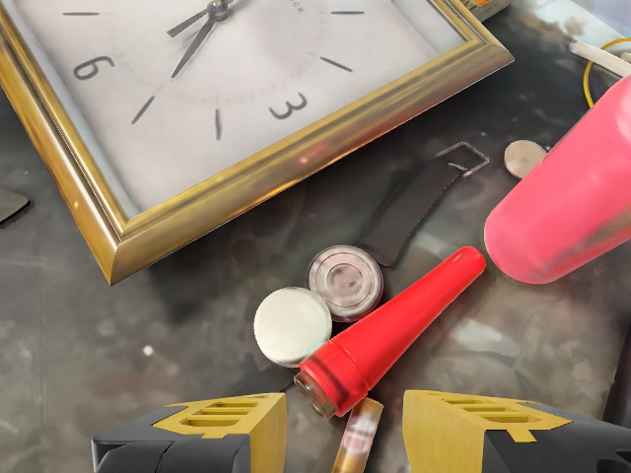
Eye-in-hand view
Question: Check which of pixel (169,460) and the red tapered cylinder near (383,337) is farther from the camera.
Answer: The red tapered cylinder near (383,337)

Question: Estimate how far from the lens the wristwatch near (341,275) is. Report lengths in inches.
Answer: 10.5 inches

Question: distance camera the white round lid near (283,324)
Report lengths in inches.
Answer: 9.7 inches

